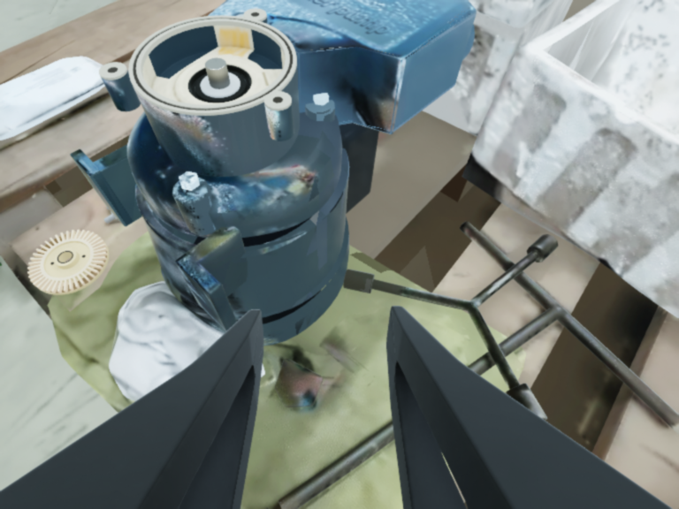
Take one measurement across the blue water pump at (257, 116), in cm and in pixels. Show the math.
Actual size ≈ 17.6 cm
Edges: (135, 49), (372, 181)
Size in pixels = sqrt((372 - 135)^2 + (181 - 49)^2) = 271 px
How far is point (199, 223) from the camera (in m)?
0.203
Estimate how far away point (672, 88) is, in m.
0.384
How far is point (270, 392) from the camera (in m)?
0.290
